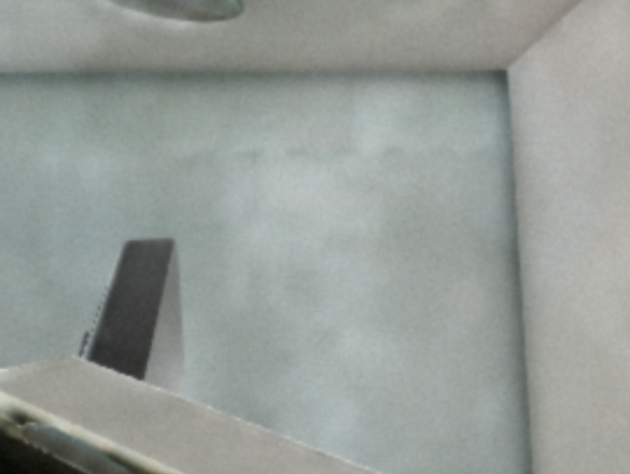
<question>Please tell me the depth of the surface at x=598, y=386 as seen from the camera.</question>
<answer>~16.3 inches</answer>
<question>Please tell me the depth of the surface at x=500, y=152 as seen from the camera.</question>
<answer>~19.7 inches</answer>
<question>Please tell me the depth of the surface at x=141, y=360 as seen from the camera.</question>
<answer>~4.8 inches</answer>
